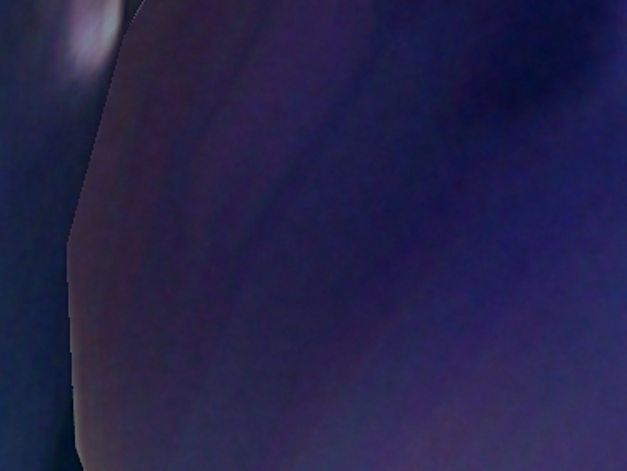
### Checking: how far is the point at x=521, y=219 from my camera right now?
39.9 in

### Could you figure out which of the point at x=10, y=134 and the point at x=609, y=124 is farther away?
The point at x=10, y=134

### Distance between the point at x=264, y=311 and the point at x=10, y=134 please
5.4 in

